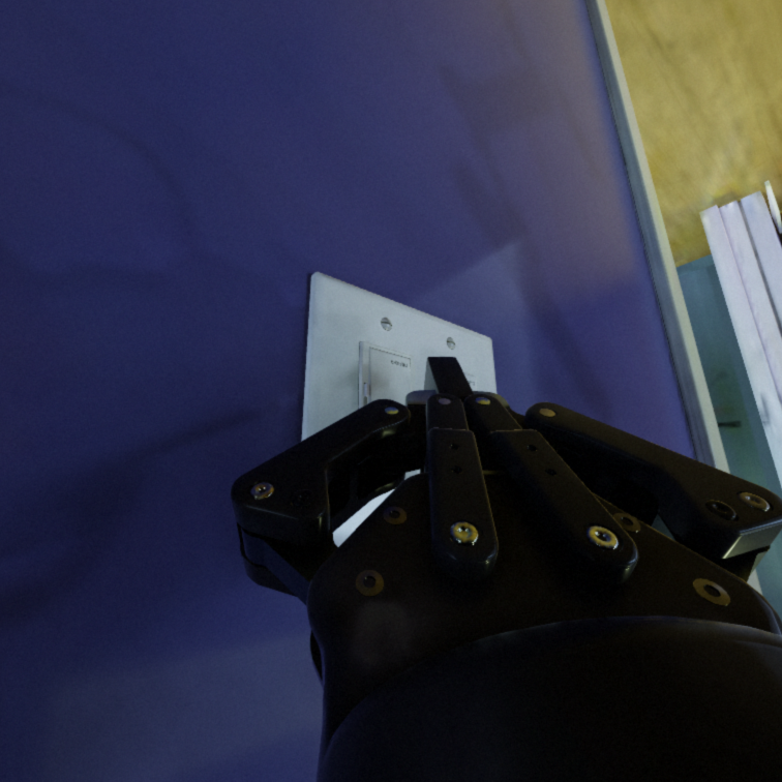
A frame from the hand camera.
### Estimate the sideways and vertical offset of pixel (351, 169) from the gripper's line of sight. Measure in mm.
Left 42 mm, up 82 mm

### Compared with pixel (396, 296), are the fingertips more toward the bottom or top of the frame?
Bottom

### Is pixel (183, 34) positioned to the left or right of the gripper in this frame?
Left

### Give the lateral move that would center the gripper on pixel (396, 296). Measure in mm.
Left 16 mm

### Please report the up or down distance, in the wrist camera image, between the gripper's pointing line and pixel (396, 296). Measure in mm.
Up 21 mm

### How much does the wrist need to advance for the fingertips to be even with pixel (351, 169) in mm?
Approximately 91 mm

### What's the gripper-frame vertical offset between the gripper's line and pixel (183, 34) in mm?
Up 134 mm

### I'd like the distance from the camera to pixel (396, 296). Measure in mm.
Approximately 210 mm

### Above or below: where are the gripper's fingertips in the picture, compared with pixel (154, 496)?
Above

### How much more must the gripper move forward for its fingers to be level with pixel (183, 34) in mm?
Approximately 68 mm

